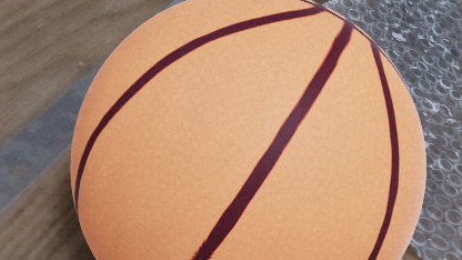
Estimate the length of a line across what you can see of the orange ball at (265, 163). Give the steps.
Actual size ≈ 10.1 cm
Endpoints: (71, 163), (426, 163)
Size in pixels = 426 - 71 = 355 px
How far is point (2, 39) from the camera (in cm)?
29.4
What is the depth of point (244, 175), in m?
0.136
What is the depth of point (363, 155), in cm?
14.4
